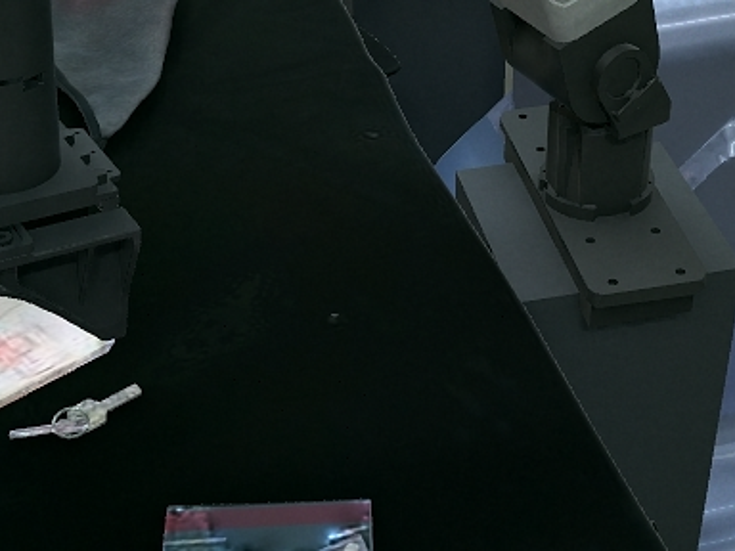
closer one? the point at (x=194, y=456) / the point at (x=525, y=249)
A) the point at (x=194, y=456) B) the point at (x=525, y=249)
A
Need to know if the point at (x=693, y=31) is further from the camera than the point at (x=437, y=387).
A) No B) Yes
B
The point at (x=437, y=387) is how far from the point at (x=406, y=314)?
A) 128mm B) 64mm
B
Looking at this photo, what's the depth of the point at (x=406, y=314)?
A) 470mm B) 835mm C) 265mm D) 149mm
B
